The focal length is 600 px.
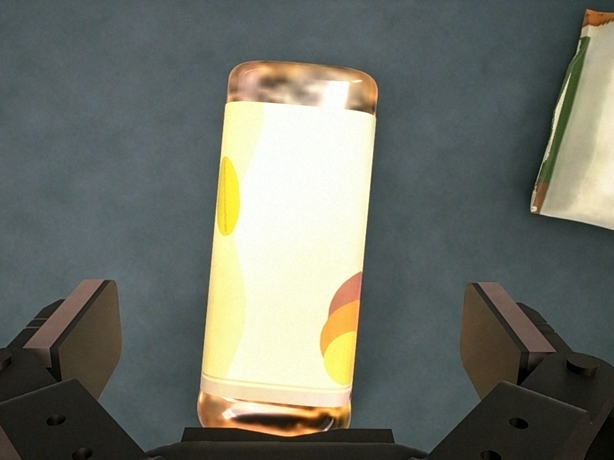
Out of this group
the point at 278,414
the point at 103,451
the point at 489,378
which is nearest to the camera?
the point at 103,451

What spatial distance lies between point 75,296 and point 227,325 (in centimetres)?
9.2

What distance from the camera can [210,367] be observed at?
22.1 centimetres

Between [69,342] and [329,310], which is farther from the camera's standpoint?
[329,310]

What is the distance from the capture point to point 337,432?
8.9cm

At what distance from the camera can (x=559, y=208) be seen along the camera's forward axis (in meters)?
0.260

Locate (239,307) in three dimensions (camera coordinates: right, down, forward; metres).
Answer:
(-0.025, 0.028, 0.218)

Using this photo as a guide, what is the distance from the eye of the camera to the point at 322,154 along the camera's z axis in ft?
0.714

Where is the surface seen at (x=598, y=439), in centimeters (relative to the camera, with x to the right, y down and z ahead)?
(4.9, 3.5, 10.1)

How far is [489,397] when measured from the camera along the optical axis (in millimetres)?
86

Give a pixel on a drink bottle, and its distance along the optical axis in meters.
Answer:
(289, 352), 0.218 meters

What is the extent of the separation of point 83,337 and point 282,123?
119 millimetres

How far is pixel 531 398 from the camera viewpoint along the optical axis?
0.283ft

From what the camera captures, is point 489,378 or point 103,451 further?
point 489,378

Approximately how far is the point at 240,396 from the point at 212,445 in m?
0.138

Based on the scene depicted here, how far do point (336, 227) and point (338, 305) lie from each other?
1.12 inches

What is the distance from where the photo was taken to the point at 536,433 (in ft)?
0.257

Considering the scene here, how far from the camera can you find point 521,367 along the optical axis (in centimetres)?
11.3
